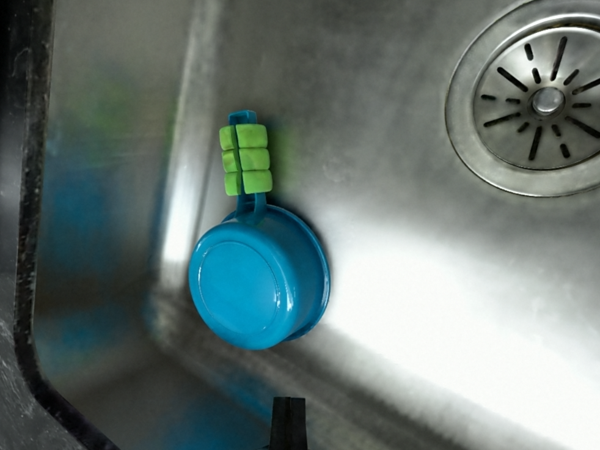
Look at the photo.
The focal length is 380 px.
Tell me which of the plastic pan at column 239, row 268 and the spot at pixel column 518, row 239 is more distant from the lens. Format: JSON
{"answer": "plastic pan at column 239, row 268"}
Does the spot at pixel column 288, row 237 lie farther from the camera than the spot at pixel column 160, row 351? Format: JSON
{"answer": false}
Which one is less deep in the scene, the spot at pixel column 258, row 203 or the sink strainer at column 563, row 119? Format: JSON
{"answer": "sink strainer at column 563, row 119"}
